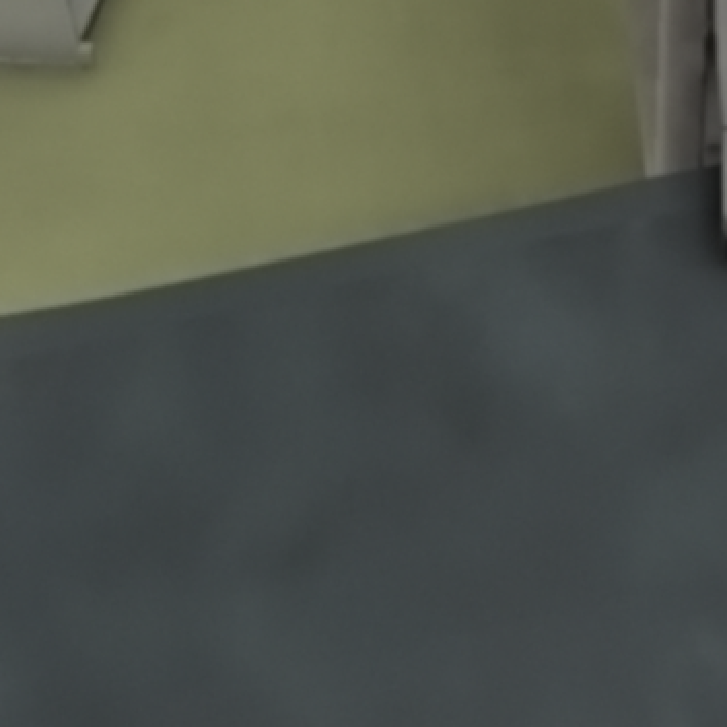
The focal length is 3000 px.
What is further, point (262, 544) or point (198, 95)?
point (198, 95)

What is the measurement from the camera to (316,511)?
460 millimetres

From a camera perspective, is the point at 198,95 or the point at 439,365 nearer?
the point at 439,365

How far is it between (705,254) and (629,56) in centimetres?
21.5

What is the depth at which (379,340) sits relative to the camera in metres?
0.470

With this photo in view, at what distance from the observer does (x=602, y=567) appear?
45.1 centimetres

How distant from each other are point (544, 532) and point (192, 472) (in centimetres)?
5.5

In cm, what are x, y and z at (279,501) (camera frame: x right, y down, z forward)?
(-1.3, 2.1, 46.1)

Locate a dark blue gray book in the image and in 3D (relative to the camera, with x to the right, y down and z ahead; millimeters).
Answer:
(517, 585), at (23, 34, 452)

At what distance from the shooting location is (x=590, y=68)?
678 millimetres

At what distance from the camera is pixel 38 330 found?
1.559 ft

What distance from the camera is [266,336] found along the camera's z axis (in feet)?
1.550

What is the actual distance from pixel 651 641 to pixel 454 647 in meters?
0.030

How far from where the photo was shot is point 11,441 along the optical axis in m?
0.469

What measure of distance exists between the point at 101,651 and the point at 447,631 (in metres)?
0.053

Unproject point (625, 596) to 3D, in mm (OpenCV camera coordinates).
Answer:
(39, 35, 449)

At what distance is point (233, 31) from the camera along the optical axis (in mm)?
706
